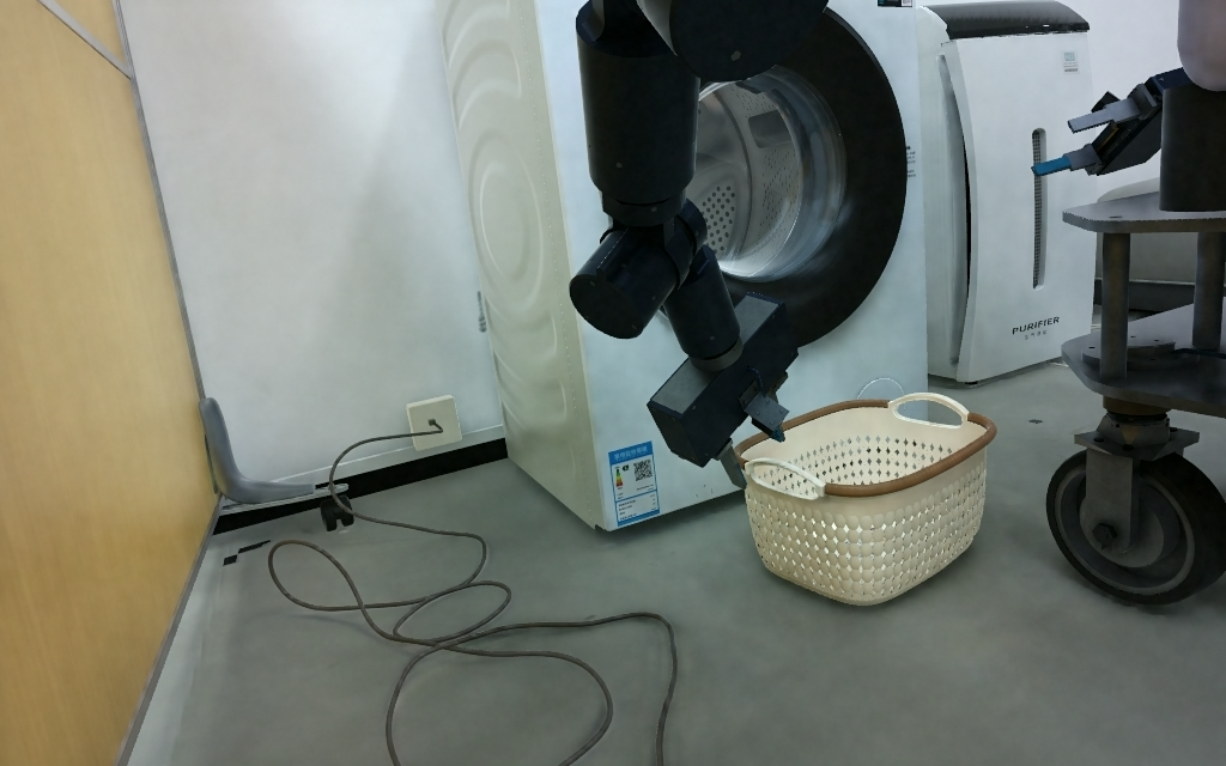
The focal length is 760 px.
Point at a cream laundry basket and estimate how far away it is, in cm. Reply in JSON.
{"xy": [839, 533], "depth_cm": 79.8}
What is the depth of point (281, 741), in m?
0.74
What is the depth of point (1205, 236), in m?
0.71
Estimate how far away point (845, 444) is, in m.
1.05
